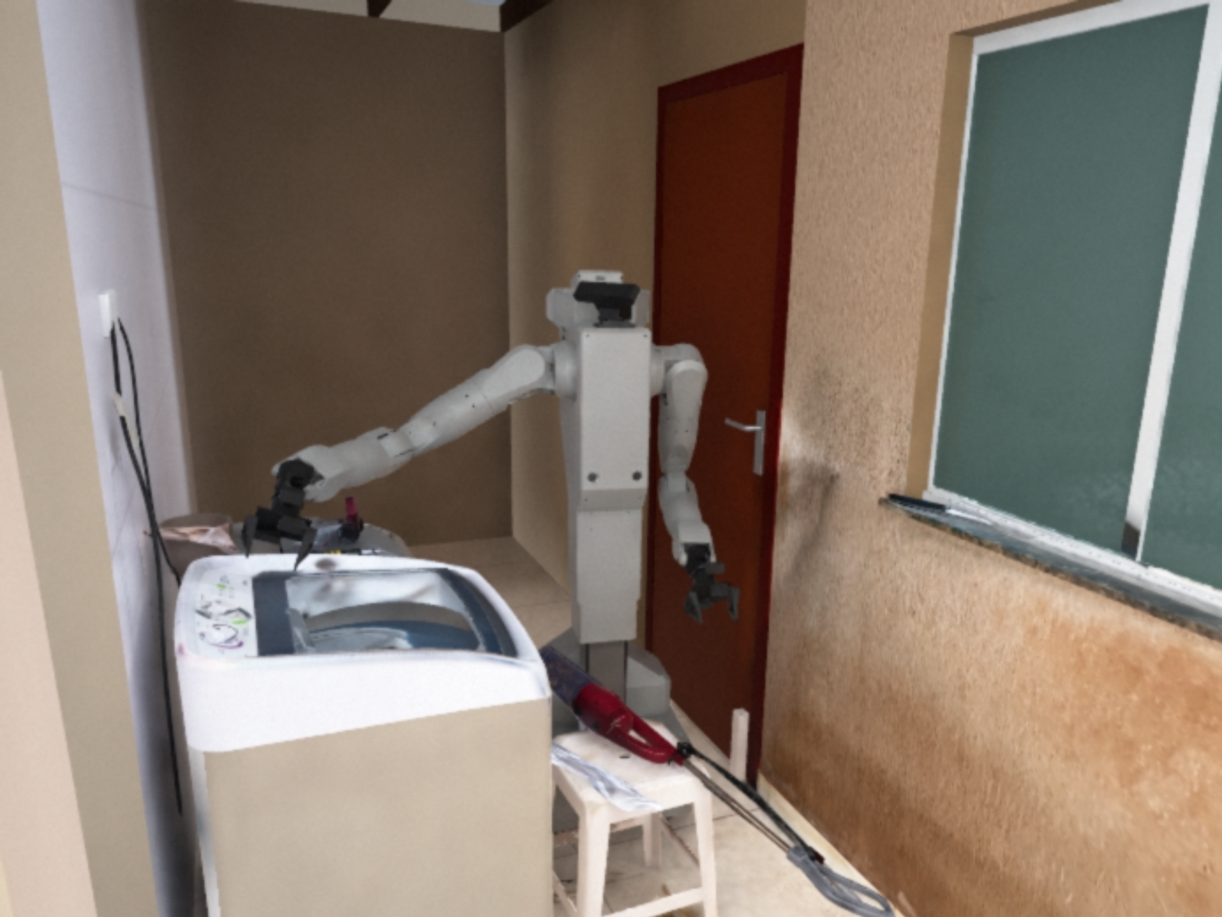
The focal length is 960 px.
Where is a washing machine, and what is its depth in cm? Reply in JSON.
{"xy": [344, 757], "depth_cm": 171.1}
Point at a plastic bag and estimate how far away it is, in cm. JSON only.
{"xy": [603, 783], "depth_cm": 218.3}
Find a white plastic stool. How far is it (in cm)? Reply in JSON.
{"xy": [605, 815], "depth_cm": 214.3}
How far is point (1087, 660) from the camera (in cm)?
180.1
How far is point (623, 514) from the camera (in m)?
2.648
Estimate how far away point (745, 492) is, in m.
2.967
